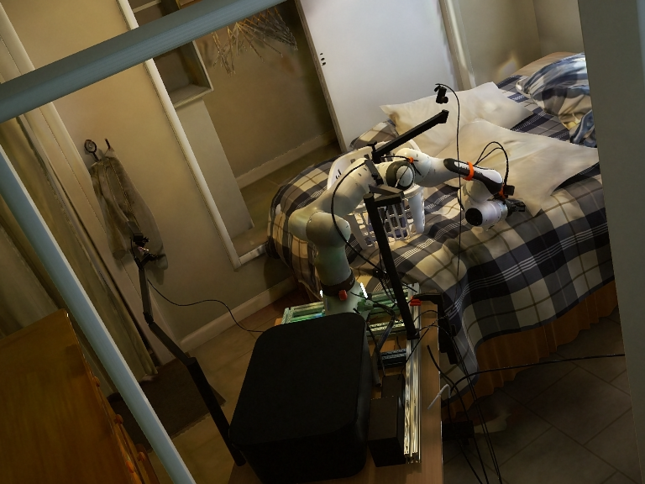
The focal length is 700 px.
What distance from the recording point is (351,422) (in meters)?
1.755

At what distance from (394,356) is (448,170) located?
722 mm

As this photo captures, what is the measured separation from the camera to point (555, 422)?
2727mm

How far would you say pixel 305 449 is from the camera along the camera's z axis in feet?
5.868

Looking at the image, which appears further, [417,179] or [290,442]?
[417,179]

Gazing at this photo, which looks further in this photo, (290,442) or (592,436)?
(592,436)

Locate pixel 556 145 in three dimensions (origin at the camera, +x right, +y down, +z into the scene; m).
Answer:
(1.006, -0.414, 3.002)

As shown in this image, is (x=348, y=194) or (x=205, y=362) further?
(x=205, y=362)

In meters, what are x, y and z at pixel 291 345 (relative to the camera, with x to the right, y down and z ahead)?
(-0.093, 0.313, 2.108)

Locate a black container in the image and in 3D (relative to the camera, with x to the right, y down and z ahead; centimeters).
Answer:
(296, 391), at (-7.3, 41.0, 191.9)

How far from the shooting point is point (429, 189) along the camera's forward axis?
127.03 inches

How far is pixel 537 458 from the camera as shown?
261.0cm

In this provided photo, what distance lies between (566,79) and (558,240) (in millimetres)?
1065

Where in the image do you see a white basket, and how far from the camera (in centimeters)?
[416,197], 277.8 centimeters

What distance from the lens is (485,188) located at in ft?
8.341

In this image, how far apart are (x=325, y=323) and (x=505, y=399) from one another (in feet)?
3.734

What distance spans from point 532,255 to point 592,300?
0.518m

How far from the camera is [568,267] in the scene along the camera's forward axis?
2819mm

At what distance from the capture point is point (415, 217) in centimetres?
281.9
